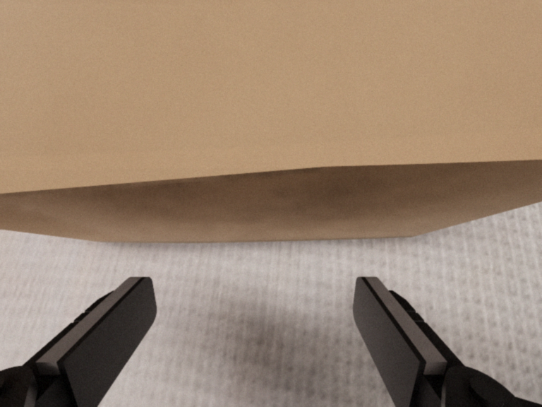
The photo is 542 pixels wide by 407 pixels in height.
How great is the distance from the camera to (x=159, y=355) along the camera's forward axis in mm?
155

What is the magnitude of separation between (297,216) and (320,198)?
2.4cm

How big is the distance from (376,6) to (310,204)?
0.211 feet

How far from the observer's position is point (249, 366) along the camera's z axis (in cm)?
14.8

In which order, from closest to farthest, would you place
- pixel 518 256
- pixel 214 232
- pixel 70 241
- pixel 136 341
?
pixel 136 341, pixel 214 232, pixel 518 256, pixel 70 241

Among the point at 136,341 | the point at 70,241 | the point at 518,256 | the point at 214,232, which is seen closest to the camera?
the point at 136,341

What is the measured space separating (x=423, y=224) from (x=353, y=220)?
42mm

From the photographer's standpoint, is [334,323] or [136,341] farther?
[334,323]

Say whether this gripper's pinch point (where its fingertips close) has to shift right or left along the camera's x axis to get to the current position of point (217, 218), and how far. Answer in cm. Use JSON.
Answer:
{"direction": "left", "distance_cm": 1.9}

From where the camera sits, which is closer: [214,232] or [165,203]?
[165,203]

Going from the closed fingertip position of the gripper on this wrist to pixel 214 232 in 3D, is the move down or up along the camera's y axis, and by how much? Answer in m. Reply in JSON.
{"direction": "up", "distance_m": 0.020}

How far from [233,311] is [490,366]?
17.5 centimetres

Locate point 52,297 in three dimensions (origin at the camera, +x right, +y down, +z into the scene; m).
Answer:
(-0.183, 0.079, 0.174)

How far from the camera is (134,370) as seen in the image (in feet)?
0.506

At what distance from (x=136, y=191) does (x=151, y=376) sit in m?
0.160

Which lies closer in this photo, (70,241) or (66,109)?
(66,109)

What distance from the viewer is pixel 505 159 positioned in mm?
48

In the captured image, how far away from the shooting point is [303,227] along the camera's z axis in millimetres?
116

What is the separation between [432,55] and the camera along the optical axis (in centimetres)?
5.6

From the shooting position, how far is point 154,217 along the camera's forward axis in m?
0.101

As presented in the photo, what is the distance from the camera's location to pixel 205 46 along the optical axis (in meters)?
0.064

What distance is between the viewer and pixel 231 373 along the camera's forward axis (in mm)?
148

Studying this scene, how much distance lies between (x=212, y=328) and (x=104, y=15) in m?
0.181

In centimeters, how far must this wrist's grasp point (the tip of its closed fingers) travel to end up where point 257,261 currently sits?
7.3

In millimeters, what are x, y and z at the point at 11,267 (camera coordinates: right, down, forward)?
(-230, 57, 185)

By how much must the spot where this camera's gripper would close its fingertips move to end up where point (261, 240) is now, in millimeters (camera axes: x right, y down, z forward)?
(0, -9, 65)

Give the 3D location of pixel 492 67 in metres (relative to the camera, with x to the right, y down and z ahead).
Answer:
(0.058, -0.035, 0.054)
